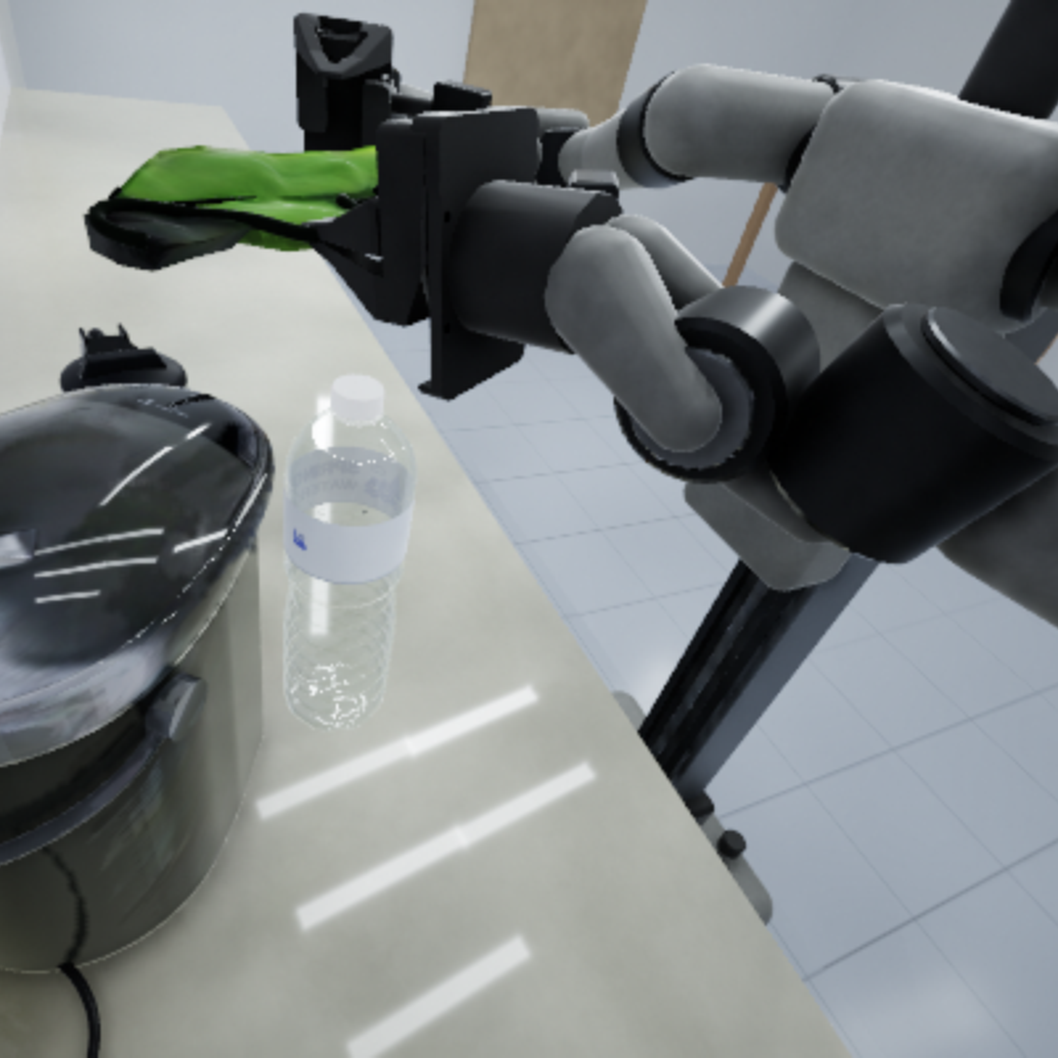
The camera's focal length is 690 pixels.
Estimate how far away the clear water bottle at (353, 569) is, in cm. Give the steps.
Physical span ≈ 8.2 cm
Endpoints: (286, 569), (404, 569)
Span in pixels = 404 - 286 = 118 px
Depth = focal length · physical span / span in pixels = 690 · 8.2 / 118 = 47.9 cm
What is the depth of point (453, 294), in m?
0.261
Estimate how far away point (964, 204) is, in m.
0.454
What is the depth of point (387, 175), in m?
0.248
